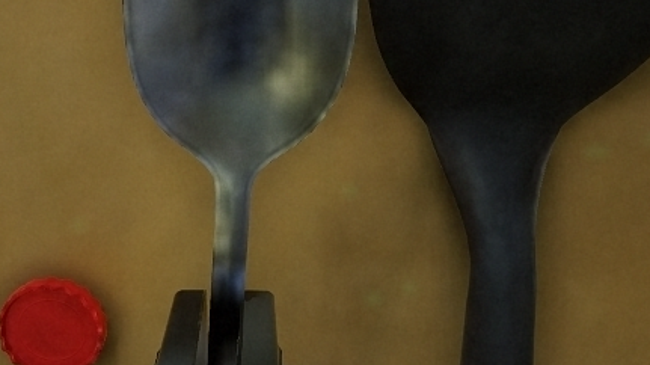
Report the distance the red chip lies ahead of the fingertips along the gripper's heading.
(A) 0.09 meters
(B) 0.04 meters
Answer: B
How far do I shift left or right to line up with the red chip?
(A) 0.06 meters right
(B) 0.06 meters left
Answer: B
